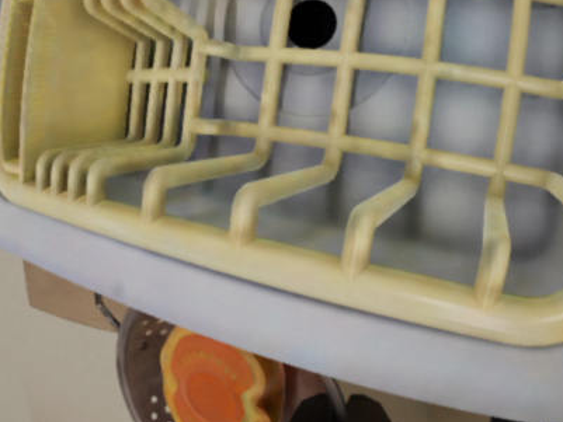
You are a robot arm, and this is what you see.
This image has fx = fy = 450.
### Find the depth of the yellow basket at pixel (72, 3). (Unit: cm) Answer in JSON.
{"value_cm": 12.5}

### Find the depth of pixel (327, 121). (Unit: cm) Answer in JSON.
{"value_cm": 14.0}

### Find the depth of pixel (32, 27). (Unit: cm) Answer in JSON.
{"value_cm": 11.6}

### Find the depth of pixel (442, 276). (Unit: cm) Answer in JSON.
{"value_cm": 10.1}

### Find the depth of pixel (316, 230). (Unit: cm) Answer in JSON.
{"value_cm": 13.2}

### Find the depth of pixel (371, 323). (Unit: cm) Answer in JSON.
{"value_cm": 8.4}

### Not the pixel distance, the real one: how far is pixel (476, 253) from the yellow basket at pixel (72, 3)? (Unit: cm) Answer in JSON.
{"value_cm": 14.7}

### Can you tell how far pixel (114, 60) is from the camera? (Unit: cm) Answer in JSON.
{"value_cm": 14.5}

